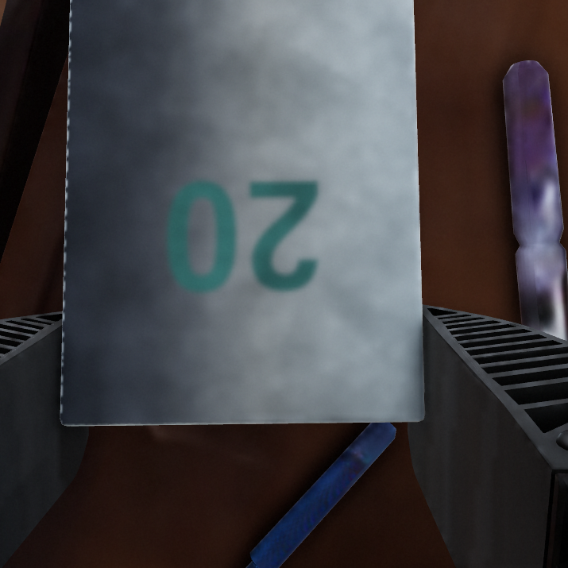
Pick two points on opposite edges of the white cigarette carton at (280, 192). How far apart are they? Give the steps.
Real span: about 5.6 cm
Edges: (65, 192), (418, 192)
Apparent span = 418 - 65 = 353 px
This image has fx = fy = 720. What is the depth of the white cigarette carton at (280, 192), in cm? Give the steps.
Distance from the camera = focal length * real span / apparent span = 720 * 5.6 / 353 = 11.4 cm
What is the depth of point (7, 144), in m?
0.248
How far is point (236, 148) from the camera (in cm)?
11.4
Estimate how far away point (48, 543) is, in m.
0.206
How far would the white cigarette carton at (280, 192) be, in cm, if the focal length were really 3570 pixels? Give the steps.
Distance from the camera = focal length * real span / apparent span = 3570 * 5.6 / 353 = 56.6 cm
